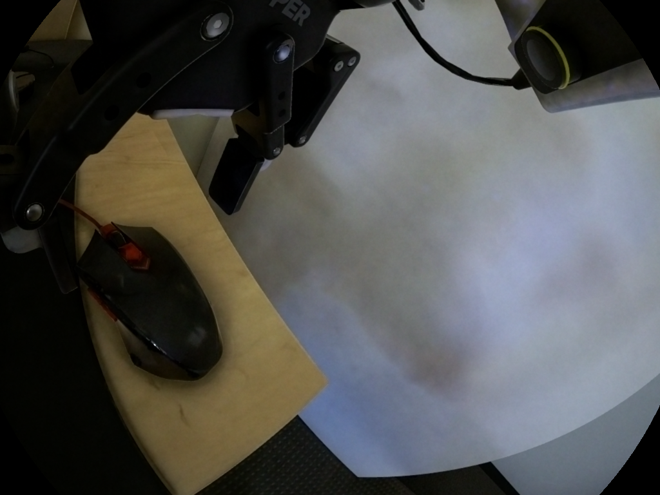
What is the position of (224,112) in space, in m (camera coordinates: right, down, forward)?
(-0.034, -0.043, 0.068)

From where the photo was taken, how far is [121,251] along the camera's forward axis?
0.115 m

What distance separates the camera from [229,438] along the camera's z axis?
0.111 meters

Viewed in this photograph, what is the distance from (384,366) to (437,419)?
0.684 feet

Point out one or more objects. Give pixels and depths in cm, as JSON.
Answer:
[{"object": "black computer mouse", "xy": [169, 344], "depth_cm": 10.3}]

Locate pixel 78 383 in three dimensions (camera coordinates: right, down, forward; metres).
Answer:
(-0.135, 0.073, 0.072)

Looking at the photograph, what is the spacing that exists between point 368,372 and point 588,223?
0.580m

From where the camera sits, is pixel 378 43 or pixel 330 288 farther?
pixel 330 288

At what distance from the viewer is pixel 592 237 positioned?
0.255 metres

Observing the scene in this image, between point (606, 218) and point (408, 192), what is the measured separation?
0.379 m

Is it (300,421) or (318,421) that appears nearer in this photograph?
(318,421)

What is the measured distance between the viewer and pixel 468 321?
0.417 metres

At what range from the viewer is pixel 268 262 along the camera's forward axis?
2.293 feet

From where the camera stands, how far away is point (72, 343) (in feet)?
0.266

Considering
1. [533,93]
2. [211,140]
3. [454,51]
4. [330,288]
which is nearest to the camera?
[533,93]

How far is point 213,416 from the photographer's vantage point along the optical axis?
0.115 m

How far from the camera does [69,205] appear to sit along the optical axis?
116 millimetres

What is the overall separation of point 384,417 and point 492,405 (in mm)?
300
